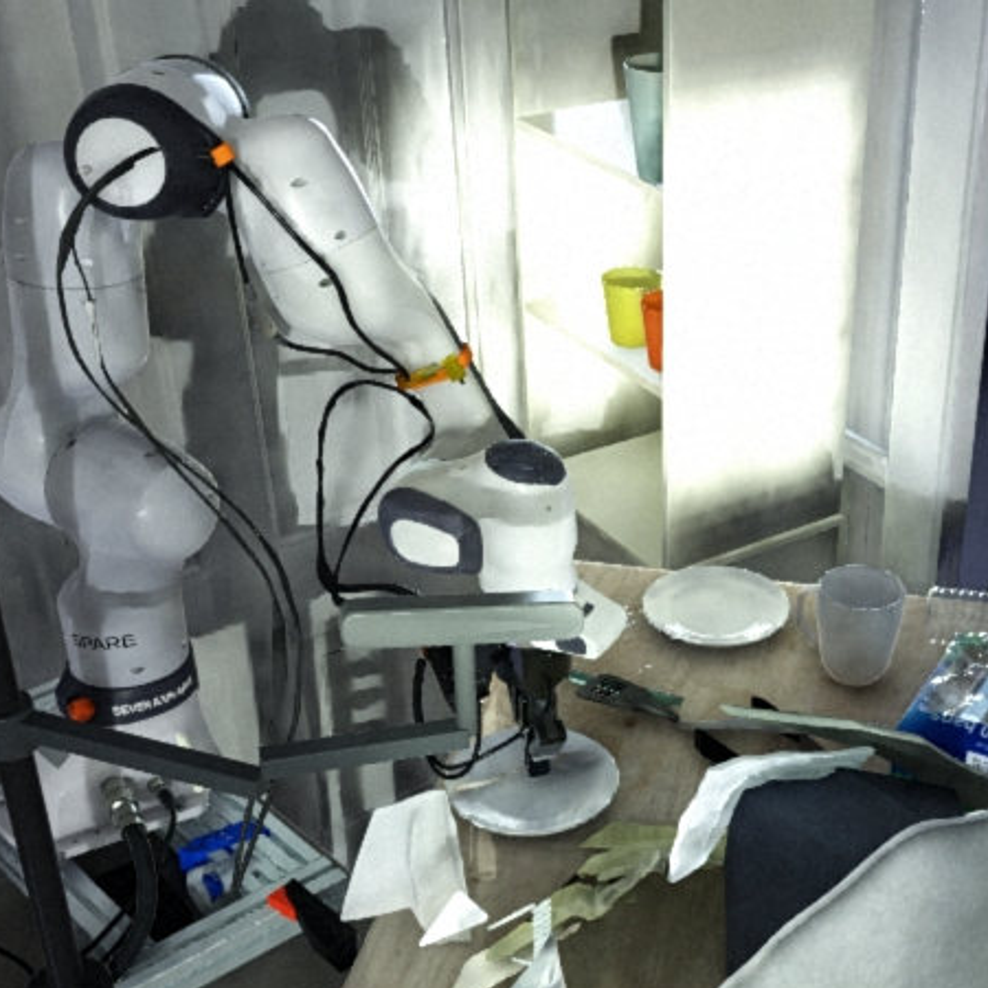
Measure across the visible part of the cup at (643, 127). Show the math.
Actual span: about 13.8 cm
Endpoints: (643, 55), (643, 179)
Span in pixels = 179 - 55 = 124 px
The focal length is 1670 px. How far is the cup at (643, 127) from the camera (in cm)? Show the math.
Depth = focal length * actual span / span in pixels = 1670 * 13.8 / 124 = 185.9 cm
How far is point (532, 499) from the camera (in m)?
1.44
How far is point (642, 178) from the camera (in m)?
1.92
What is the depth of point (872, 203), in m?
2.11
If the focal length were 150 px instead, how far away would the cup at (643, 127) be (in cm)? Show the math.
Depth = focal length * actual span / span in pixels = 150 * 13.8 / 124 = 16.7 cm
